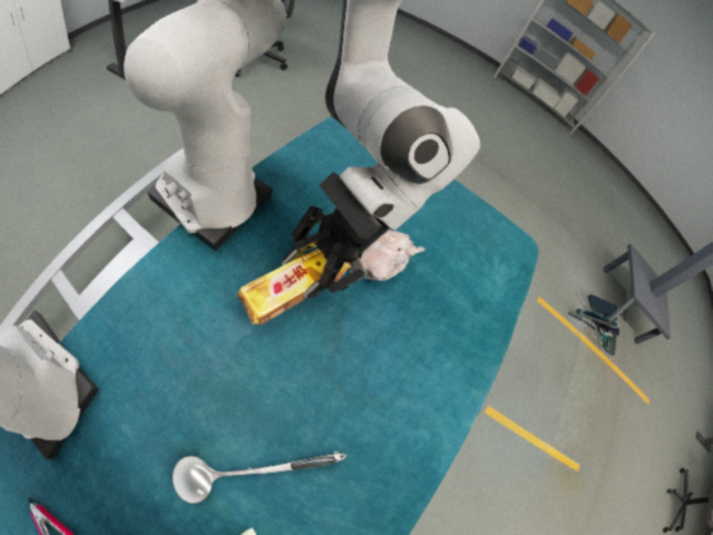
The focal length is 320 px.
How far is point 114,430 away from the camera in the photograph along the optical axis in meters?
0.363

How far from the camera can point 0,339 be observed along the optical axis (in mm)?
269

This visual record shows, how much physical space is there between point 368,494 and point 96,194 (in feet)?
5.789

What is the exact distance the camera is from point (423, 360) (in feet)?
1.861

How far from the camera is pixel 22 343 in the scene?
282mm

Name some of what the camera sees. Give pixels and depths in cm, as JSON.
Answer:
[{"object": "silver ladle", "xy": [187, 472], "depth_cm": 36.5}, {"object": "yellow snack packet", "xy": [257, 295], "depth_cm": 45.9}]

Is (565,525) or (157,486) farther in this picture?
(565,525)

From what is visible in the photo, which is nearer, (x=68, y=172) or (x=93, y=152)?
(x=68, y=172)

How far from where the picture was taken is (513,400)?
1353mm

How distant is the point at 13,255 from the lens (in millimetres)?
962

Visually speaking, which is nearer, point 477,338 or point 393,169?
point 393,169

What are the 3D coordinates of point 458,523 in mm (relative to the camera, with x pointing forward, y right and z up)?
(1018, 436, -1093)

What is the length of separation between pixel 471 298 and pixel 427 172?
393 mm

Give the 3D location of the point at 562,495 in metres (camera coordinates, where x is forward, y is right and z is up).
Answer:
(1.155, 1.096, -1.215)

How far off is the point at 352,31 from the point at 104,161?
180.1 centimetres

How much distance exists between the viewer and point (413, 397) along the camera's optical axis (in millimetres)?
530

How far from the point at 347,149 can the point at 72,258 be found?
1171 millimetres

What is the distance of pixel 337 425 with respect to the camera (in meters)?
0.476
